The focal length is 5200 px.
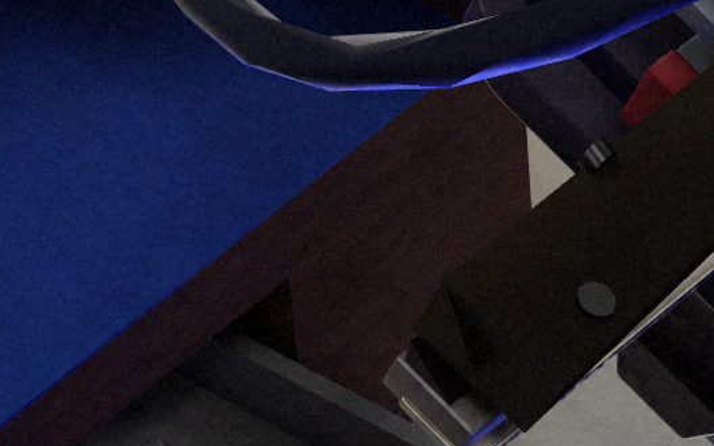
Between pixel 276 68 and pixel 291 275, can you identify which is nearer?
pixel 276 68

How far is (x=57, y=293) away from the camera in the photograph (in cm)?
58.2

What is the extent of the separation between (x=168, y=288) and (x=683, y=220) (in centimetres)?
14.9

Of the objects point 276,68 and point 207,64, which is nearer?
point 276,68

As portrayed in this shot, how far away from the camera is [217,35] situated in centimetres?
39.1

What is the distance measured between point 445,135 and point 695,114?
0.166m

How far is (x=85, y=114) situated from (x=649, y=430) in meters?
0.084

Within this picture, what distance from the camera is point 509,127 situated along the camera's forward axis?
0.623 metres

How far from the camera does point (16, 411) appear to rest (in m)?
0.567

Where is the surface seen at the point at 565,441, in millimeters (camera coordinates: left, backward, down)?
(-26, -638, 27)

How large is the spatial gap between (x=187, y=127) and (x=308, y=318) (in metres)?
0.026

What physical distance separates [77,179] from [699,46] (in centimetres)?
14.4

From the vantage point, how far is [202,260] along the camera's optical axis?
0.585m

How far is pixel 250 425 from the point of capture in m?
0.609

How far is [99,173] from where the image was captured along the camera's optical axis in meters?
0.598

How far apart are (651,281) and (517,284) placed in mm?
12

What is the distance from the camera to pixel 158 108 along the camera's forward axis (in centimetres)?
60.6

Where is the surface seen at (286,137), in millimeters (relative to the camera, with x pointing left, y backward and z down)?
(8, -601, -10)

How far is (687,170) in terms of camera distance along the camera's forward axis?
443 mm

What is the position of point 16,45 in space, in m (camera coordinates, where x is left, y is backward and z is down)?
(0.040, -0.617, -0.021)
